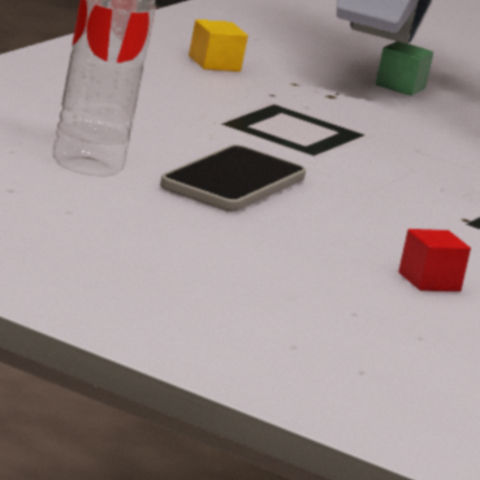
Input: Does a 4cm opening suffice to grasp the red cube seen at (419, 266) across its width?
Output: No.
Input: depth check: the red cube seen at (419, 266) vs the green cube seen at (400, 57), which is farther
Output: green cube
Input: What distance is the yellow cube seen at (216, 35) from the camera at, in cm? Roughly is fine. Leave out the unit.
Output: 319
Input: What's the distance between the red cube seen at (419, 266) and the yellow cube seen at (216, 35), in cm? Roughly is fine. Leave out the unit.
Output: 55
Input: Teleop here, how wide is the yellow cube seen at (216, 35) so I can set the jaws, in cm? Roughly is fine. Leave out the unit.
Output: 5
